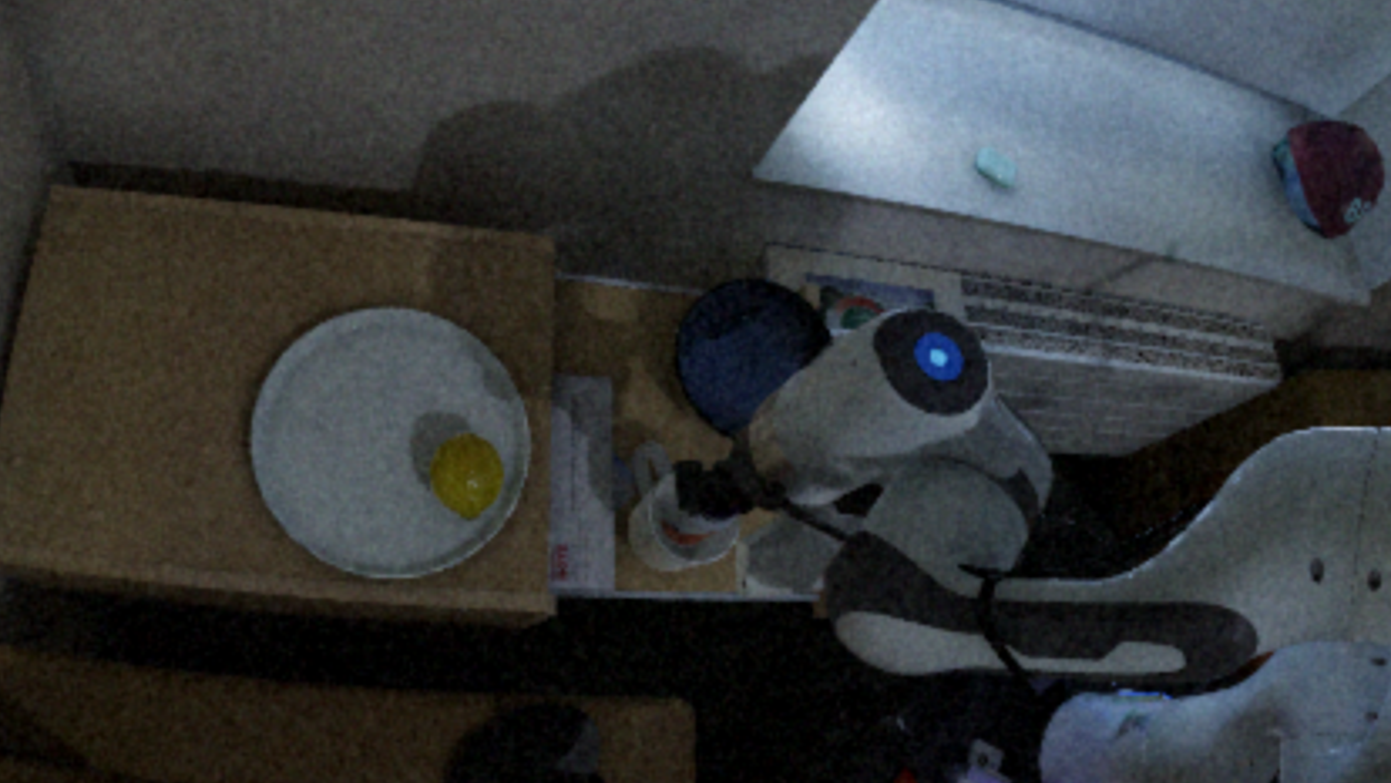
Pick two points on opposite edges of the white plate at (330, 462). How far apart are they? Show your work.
True span ≈ 26.2 cm
Edges: (292, 346), (487, 540)
Span in the image = sqrt((487 - 292)^2 + (540 - 346)^2) = 275 px
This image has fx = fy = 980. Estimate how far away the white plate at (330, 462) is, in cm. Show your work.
Depth = focal length * true span / span in the image = 980 * 26.2 / 275 = 93.4 cm
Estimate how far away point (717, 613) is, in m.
1.69
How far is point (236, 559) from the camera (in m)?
0.82
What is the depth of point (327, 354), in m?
0.91
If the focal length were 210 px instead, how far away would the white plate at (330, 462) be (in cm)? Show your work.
Depth = focal length * true span / span in the image = 210 * 26.2 / 275 = 20.0 cm
